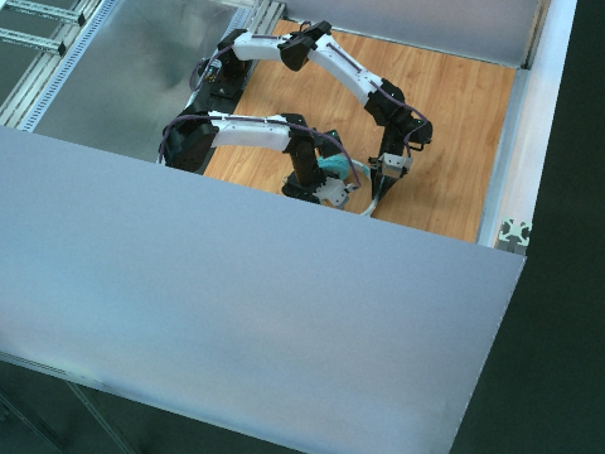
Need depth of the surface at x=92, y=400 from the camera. ~1.93 m.
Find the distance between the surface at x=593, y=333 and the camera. ~2.54 m.
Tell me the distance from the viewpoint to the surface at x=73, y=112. ~2.13 m.
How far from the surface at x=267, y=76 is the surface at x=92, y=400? ~0.97 m.
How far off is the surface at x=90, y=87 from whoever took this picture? ~2.18 m.
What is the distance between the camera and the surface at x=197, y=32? ~2.28 m.
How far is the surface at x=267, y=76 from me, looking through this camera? ~2.18 m.
